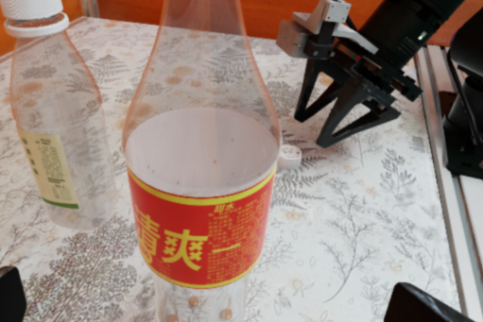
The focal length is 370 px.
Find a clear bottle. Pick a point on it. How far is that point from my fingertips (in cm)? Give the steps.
Where the fingertips would meet: at (201, 293), depth ≈ 9.2 cm
Clear bottle: at (207, 158), depth ≈ 13.8 cm
Ahead = object depth - fingertip depth = 13.8 - 9.2 = 4.6 cm
Right of the fingertips ≈ 0.3 cm
Down from the fingertips ≈ -3.3 cm
Total distance = √(ahead² + right² + down²) = √(4.6² + 0.3² + (-3.3)²) = 5.7 cm
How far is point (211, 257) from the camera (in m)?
0.169
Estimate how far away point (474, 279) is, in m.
0.303
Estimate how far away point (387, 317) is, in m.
0.090
